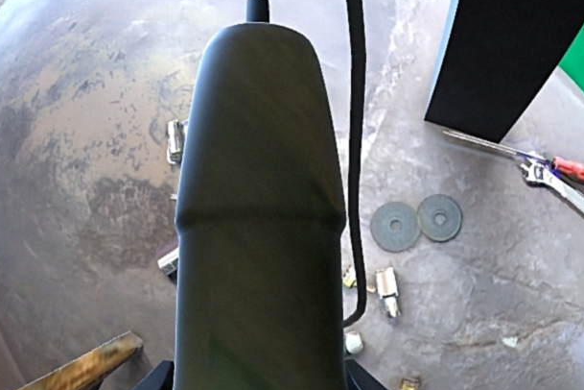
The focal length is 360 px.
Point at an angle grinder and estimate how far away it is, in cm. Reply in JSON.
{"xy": [279, 141], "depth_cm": 11.7}
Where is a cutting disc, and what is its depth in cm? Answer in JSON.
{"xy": [449, 209], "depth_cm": 49.1}
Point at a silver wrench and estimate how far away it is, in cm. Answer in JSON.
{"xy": [583, 205], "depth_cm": 40.6}
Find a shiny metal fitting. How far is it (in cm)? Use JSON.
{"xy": [385, 283], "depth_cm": 45.9}
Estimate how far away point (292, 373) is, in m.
0.088
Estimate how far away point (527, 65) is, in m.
0.326
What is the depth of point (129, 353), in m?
0.500
